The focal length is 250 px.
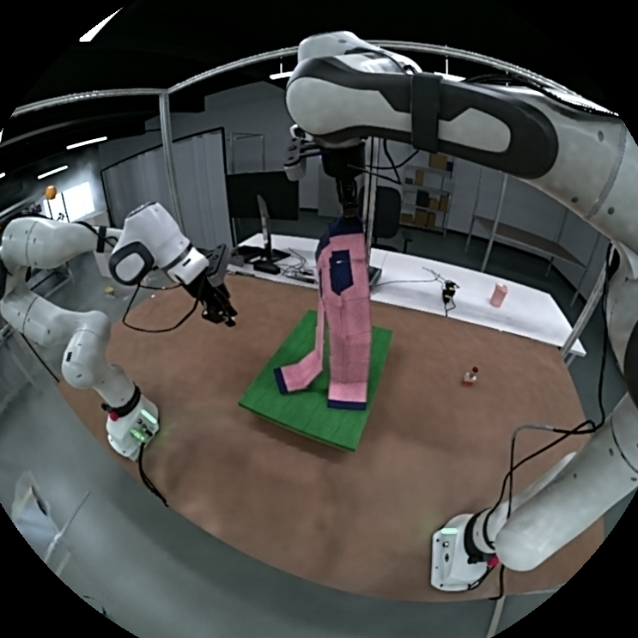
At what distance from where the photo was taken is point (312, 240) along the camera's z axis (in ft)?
6.427

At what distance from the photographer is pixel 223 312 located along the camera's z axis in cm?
57.6

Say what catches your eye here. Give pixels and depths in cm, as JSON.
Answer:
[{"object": "screen", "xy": [273, 197], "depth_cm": 139.1}, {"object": "jogging trousers", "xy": [351, 379], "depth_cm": 68.9}]

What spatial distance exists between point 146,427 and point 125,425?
74mm

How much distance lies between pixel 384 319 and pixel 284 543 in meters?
0.966

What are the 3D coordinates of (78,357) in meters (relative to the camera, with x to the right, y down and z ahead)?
(-0.544, 0.089, 0.380)

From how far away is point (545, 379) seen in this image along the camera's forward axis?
798 millimetres

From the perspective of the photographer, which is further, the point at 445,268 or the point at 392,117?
the point at 445,268

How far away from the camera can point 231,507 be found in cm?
49.7

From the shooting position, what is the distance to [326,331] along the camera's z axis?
95.0 cm

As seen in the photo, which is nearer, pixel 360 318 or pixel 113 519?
pixel 360 318

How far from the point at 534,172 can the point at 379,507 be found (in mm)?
711

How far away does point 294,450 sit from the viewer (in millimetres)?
646

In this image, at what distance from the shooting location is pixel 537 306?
4.209ft

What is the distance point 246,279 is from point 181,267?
39.87 inches

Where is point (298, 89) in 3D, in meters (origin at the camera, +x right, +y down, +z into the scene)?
(-0.018, -0.209, 0.162)

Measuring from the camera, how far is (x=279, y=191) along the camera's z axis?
53.42 inches

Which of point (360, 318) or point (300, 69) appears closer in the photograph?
point (300, 69)
